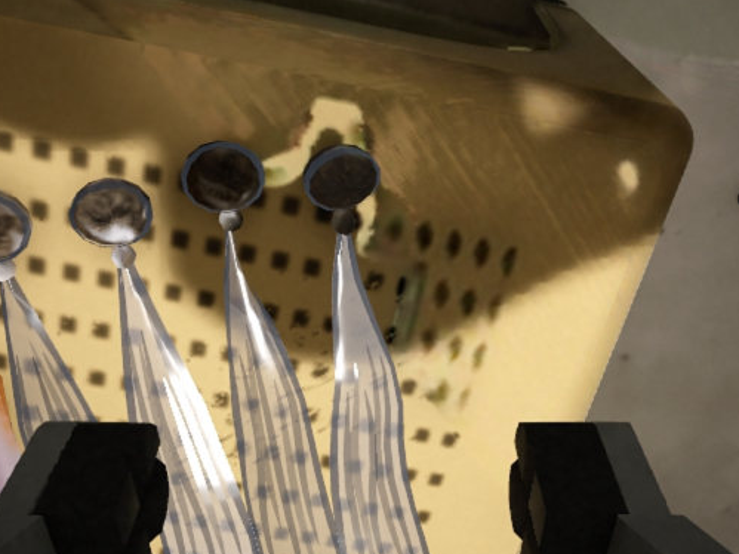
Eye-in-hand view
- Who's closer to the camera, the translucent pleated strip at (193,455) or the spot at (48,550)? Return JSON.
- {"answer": "spot at (48,550)"}
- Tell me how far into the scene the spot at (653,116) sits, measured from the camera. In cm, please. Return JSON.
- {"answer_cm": 22.6}
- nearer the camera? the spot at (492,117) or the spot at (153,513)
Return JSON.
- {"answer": "spot at (153,513)"}
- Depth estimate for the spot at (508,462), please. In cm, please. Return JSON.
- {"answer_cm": 27.8}
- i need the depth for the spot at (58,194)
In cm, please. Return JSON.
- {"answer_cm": 22.1}
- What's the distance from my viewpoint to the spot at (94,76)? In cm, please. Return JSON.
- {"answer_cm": 20.7}
